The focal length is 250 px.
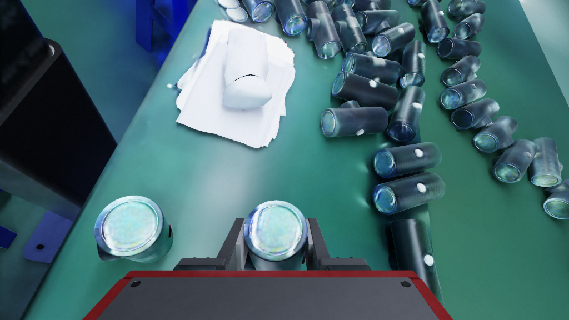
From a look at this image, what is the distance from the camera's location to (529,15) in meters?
1.016

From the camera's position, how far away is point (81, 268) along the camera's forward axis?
0.856 feet

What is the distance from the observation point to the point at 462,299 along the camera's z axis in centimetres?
38.7

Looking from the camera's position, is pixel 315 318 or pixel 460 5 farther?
pixel 460 5

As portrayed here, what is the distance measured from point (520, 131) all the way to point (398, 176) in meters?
0.449

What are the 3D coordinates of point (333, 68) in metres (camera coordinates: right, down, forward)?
(0.099, -0.187, 0.511)

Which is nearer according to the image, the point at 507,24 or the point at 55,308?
the point at 55,308

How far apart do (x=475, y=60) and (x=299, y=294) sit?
2.437 feet

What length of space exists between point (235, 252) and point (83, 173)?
479mm

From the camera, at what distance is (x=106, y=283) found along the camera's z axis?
26.2 cm

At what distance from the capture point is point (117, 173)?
12.12 inches

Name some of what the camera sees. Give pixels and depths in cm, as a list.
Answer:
- dark cylinder (430, 15): 64.8 cm

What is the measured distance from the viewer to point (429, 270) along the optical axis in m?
0.325

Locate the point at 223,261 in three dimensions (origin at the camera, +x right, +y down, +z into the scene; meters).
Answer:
(-0.034, 0.058, 0.141)

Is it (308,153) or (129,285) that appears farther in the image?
(308,153)

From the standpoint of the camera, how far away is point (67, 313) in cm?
24.4

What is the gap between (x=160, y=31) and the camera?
1.374 m

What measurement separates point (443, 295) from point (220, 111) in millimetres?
437
